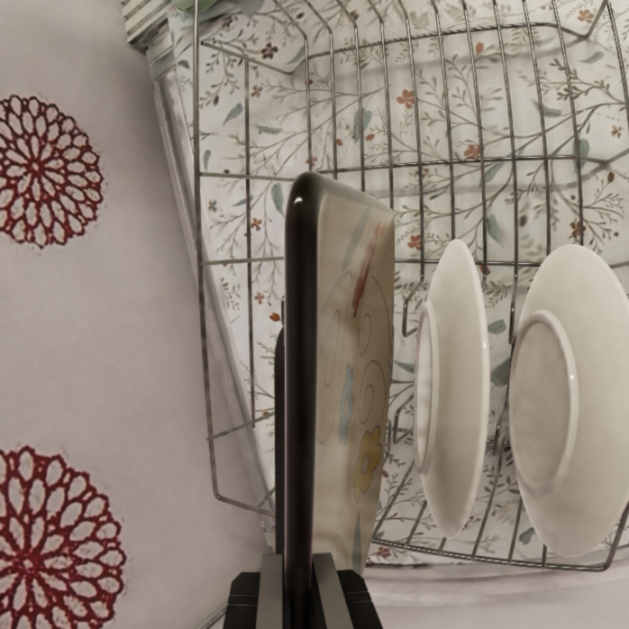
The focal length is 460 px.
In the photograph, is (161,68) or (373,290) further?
(161,68)

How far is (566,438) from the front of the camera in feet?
0.69

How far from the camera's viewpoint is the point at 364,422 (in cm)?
25.5

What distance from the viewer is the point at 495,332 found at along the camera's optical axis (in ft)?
1.20

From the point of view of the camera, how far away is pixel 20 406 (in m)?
0.33

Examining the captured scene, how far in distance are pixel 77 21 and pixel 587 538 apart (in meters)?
0.70

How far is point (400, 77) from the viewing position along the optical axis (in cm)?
36.3

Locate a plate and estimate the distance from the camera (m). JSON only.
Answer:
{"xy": [444, 414], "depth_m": 0.230}

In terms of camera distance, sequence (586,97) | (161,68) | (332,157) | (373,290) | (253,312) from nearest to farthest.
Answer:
(373,290) → (586,97) → (332,157) → (253,312) → (161,68)

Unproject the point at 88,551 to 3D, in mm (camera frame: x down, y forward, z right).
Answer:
(225, 350, -202)

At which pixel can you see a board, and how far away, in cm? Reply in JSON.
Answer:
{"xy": [341, 488], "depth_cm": 20.3}

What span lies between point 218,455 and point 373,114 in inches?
16.26

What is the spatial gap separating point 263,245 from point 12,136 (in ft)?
0.93

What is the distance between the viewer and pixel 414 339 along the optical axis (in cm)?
39.9

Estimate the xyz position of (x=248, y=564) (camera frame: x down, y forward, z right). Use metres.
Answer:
(0.319, 0.518, -0.077)

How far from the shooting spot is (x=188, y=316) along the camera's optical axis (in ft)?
1.75

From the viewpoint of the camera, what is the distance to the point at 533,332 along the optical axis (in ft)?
0.90

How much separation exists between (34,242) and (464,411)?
0.39 meters

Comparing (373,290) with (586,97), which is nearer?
(373,290)
